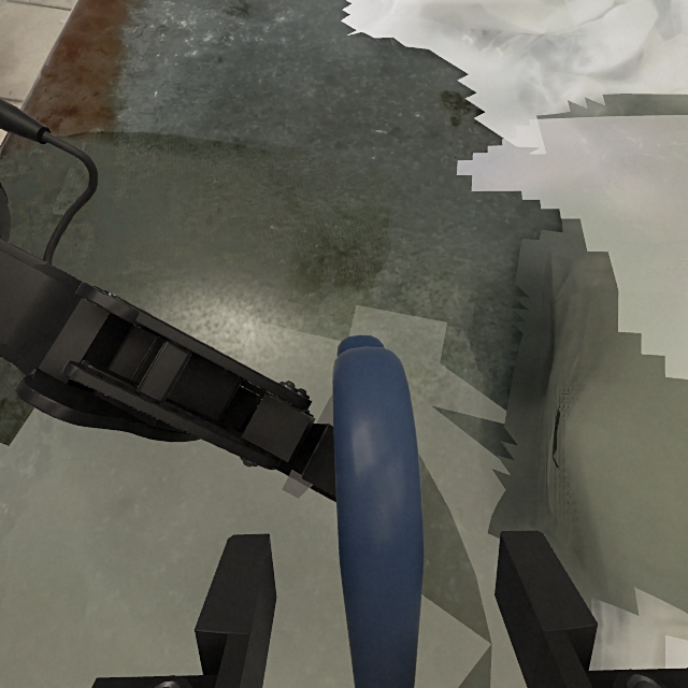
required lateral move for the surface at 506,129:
right
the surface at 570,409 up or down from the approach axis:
down
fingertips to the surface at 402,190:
334mm
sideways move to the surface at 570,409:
right by 108mm
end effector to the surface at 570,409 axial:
153mm
